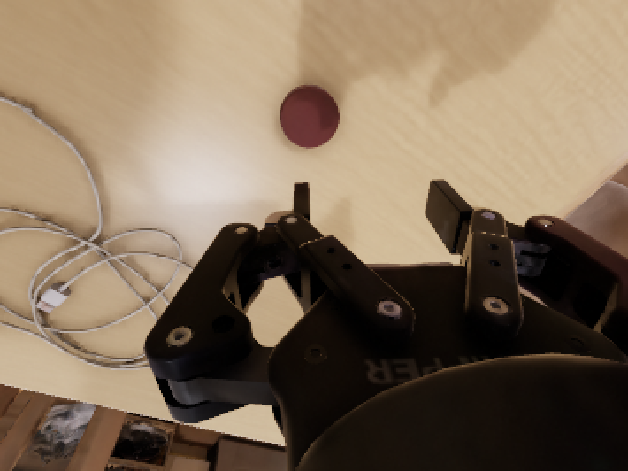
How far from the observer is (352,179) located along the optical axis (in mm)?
244

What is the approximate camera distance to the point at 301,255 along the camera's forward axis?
4.06 inches

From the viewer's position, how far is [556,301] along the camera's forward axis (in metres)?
0.113

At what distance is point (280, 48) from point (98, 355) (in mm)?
322

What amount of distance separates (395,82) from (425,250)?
0.500ft

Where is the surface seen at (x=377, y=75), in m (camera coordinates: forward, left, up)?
(0.204, -0.043, 0.109)

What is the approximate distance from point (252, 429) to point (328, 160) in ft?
1.197

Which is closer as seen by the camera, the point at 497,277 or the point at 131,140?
the point at 497,277

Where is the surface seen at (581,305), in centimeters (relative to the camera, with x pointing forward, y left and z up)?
(10.7, -9.0, -2.3)

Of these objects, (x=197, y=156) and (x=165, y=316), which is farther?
(x=197, y=156)

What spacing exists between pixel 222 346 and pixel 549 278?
0.124 metres

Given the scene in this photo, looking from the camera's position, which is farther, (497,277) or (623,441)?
(497,277)

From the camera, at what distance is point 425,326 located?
80 millimetres

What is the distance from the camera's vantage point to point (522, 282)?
125 mm

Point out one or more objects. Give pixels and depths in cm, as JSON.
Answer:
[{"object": "dark maroon bottle cap", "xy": [312, 123], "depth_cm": 20.5}]

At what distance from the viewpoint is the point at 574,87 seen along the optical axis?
0.733ft

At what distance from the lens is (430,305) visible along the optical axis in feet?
0.281

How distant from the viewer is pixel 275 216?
134mm
